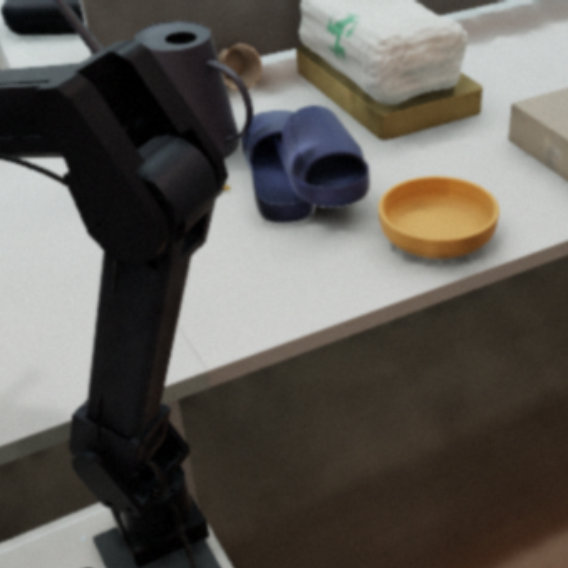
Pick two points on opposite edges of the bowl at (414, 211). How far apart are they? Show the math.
Actual size: about 15.0 cm
Opposite edges: (378, 217), (497, 217)
Apparent size = 497 - 378 = 119 px
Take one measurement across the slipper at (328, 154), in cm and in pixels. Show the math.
Actual size: about 10.1 cm
Opposite edges: (288, 175), (356, 141)
Apparent size = sqrt((356 - 288)^2 + (175 - 141)^2) = 76 px
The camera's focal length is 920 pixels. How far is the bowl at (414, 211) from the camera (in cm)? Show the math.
Distance from the camera = focal length * actual size / apparent size = 920 * 15.0 / 119 = 116.0 cm
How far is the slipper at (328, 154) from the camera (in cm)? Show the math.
Distance from the camera = focal length * actual size / apparent size = 920 * 10.1 / 76 = 122.3 cm
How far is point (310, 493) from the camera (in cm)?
183.6
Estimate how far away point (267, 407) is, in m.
2.023
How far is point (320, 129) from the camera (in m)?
1.217
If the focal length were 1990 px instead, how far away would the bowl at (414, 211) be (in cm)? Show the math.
Distance from the camera = focal length * actual size / apparent size = 1990 * 15.0 / 119 = 250.8 cm
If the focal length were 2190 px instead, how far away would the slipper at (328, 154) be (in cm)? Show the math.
Distance from the camera = focal length * actual size / apparent size = 2190 * 10.1 / 76 = 291.0 cm
